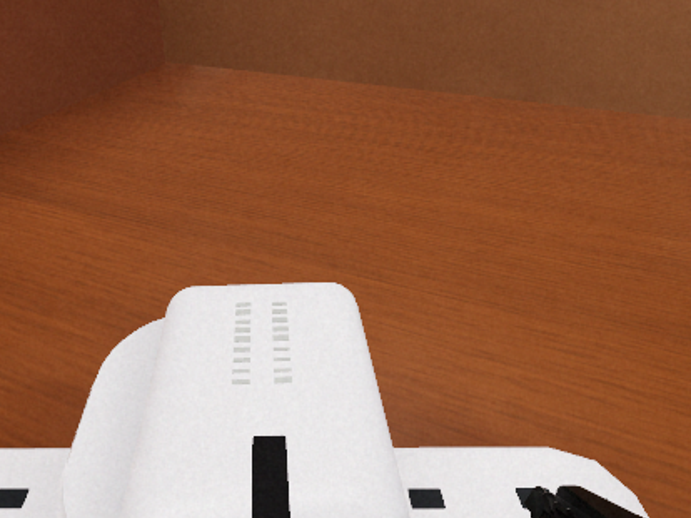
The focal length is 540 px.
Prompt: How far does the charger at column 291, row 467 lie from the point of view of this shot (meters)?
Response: Roughly 0.082 meters.

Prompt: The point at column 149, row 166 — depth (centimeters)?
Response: 30.2 centimeters, roughly.

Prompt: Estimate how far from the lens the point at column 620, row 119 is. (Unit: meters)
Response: Somewhere near 0.390 meters.

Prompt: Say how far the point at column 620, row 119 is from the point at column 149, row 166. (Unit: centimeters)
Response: About 31.5 centimeters.

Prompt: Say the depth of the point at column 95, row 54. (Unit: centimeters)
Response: Looks like 39.3 centimeters.

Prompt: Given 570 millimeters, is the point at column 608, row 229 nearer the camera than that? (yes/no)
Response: yes

